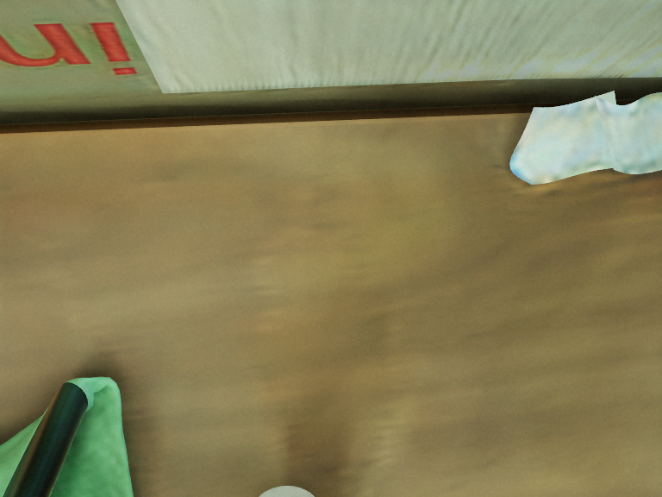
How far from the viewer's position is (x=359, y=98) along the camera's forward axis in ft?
0.678

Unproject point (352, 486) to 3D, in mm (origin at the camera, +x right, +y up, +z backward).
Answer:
(6, -65, -198)

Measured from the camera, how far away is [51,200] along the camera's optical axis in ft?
0.635

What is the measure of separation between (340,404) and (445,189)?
0.065 metres

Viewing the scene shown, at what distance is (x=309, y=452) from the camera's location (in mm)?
198

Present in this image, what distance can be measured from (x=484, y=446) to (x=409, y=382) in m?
0.027

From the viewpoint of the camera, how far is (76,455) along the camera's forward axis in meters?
0.192

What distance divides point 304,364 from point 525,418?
6.3 centimetres

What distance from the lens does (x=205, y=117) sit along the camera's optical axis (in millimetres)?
196

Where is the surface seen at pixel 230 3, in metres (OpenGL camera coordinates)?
(-0.019, 0.047, -0.139)

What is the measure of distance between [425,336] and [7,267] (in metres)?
0.114

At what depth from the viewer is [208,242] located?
0.195 m

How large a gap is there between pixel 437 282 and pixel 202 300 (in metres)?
0.064

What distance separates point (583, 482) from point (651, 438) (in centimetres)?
2.2

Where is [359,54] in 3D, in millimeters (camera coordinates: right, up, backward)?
(7, 45, -168)

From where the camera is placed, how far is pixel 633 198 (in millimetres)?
199

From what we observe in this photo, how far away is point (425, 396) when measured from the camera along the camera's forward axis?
19.9 cm

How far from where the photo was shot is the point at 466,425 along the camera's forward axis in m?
0.199
